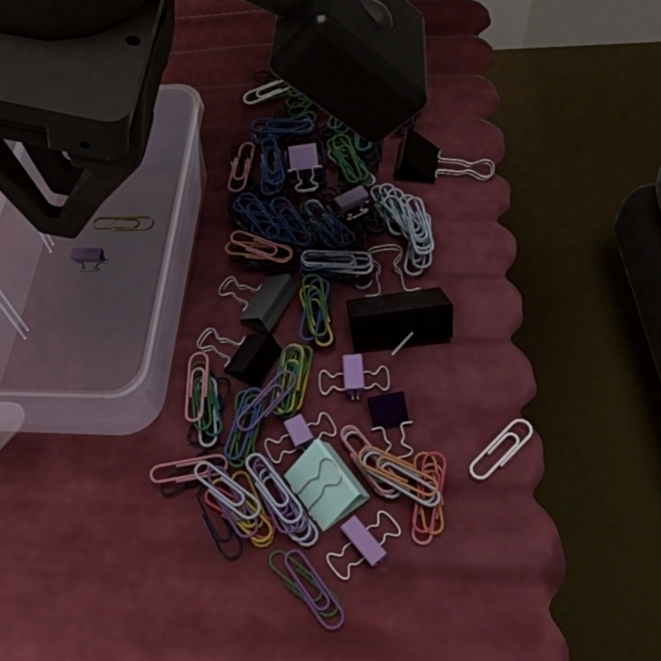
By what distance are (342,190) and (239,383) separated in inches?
3.94

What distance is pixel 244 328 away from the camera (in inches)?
11.53

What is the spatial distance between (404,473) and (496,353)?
0.215ft

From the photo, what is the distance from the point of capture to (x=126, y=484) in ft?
0.855

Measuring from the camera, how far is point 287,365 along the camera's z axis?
273 millimetres

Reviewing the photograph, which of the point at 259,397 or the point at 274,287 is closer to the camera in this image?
the point at 259,397

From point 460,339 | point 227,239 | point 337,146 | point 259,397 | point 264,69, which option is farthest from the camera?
point 264,69

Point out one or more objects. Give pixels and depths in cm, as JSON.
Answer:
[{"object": "mint binder clip", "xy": [339, 495], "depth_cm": 24.2}, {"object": "large black binder clip", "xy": [393, 314], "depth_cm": 27.0}, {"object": "small dark binder clip", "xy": [387, 409], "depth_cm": 26.2}]

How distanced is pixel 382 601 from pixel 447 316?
10.6cm

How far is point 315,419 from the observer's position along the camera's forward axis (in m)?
0.269

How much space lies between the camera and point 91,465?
26.5 centimetres

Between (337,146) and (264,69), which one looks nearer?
(337,146)

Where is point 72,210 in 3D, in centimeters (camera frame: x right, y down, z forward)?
(-9.1, -4.2, 24.5)

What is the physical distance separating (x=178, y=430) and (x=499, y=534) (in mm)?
122

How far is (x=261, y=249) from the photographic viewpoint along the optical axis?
0.982 feet

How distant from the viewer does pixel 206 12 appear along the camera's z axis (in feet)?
1.312

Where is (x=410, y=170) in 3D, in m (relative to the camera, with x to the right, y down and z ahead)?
(0.036, -0.073, 0.326)

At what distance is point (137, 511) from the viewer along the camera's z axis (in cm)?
25.3
